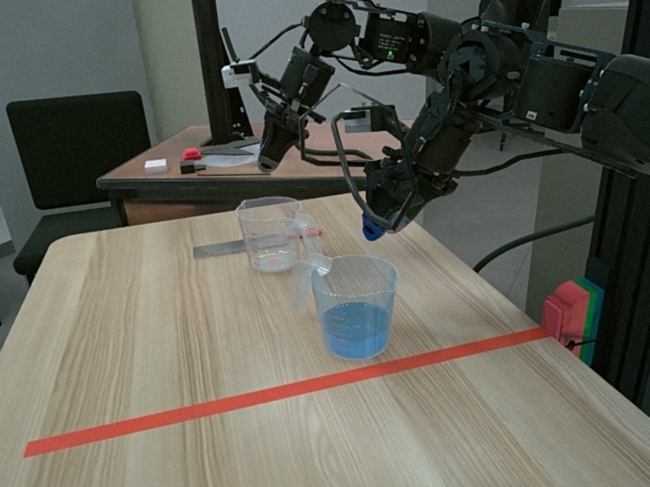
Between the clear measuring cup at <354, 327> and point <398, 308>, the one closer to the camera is the clear measuring cup at <354, 327>.
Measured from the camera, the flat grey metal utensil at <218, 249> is 84.5 centimeters away.
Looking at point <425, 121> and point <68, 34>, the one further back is point <68, 34>.
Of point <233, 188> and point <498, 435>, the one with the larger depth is point <233, 188>.
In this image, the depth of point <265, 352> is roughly 59.4 centimeters.
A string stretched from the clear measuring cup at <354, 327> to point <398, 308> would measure 13.5 centimeters.
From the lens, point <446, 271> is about 74.0 centimeters away.
